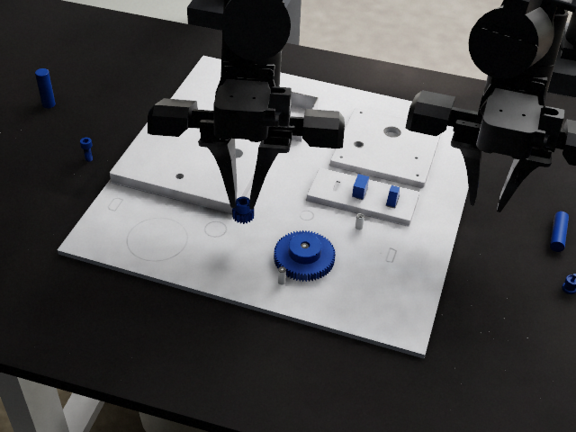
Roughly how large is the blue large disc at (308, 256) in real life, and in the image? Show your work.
Real size ≈ 6.3 cm
Edge pixels: (273, 256), (335, 256)
Apparent size = 335 - 273 = 62 px
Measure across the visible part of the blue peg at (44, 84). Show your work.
Real size ≈ 5.0 cm
Edge pixels: (41, 68), (49, 107)
Apparent size = √((49 - 41)² + (107 - 68)²) = 40 px
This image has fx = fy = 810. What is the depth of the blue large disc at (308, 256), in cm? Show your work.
Depth = focal length · real size / apparent size = 810 · 6.3 / 62 = 82.3 cm
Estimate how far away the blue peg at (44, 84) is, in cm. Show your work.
Depth = focal length · real size / apparent size = 810 · 5.0 / 40 = 101.2 cm
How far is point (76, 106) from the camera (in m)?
1.009
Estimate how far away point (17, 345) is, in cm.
74.7
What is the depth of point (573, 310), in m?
0.799
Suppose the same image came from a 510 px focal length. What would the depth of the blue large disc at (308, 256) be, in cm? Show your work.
Depth = focal length · real size / apparent size = 510 · 6.3 / 62 = 51.8 cm
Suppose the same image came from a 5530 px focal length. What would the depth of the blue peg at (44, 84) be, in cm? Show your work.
Depth = focal length · real size / apparent size = 5530 · 5.0 / 40 = 691.2 cm
